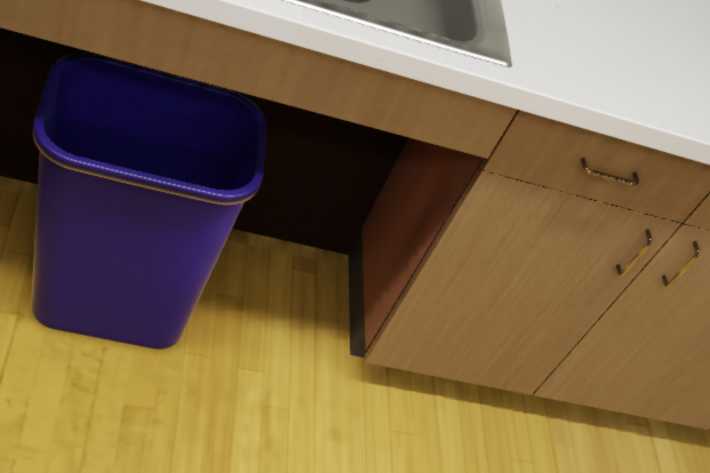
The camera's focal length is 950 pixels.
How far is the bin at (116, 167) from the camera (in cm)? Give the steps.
Actual size: about 33.5 cm
Opposite edges: (38, 181), (229, 233)
Apparent size = sqrt((229 - 38)^2 + (233 - 181)^2) = 198 px
Depth = focal length * actual size / apparent size = 950 * 33.5 / 198 = 160.7 cm
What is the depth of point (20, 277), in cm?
197.3
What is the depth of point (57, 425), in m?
1.80
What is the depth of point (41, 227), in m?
1.70
